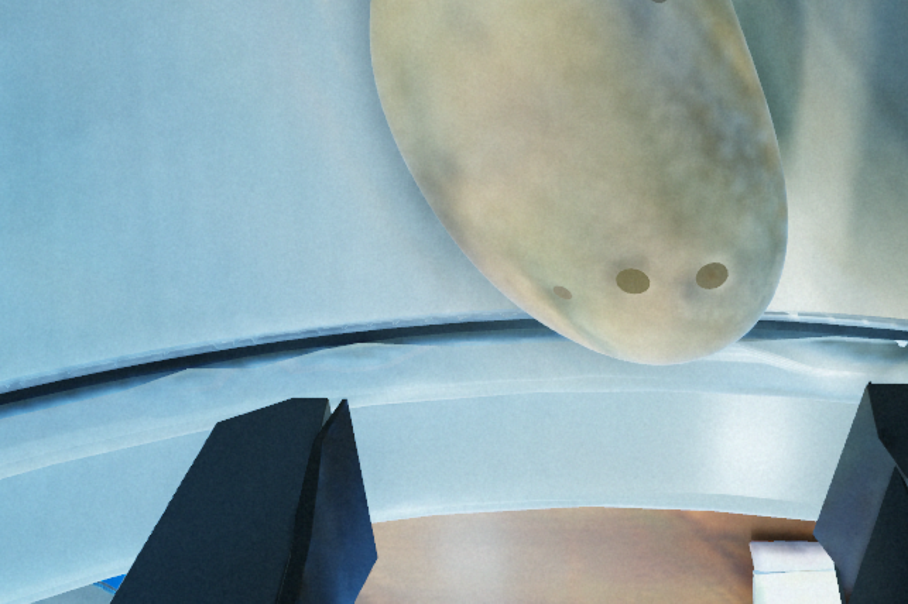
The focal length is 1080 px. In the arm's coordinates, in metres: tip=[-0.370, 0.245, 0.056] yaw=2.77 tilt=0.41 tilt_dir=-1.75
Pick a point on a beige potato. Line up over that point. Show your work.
Beige potato: at (575, 153)
Going straight down, the gripper lands at: (611, 306)
Offset right in the picture ≈ -0.003 m
Offset up in the picture ≈ 0.030 m
Picture right, in the arm's axes = (cos(yaw), sin(yaw)) = (cos(2.77), sin(2.77)) = (-0.932, 0.363)
Picture up, in the arm's axes = (-sin(yaw), cos(yaw)) = (-0.363, -0.932)
Move = offset right · picture right + offset up · picture up = -0.003 · (-0.932, 0.363) + 0.030 · (-0.363, -0.932) = (-0.008, -0.029) m
Target = tip + move = (-0.370, 0.245) + (-0.008, -0.029) = (-0.378, 0.216) m
Distance to move = √((-0.008)² + (-0.029)²) = 0.030 m
Lined up before the move (within 0.02 m)? 0.030 ≥ 0.02, so no
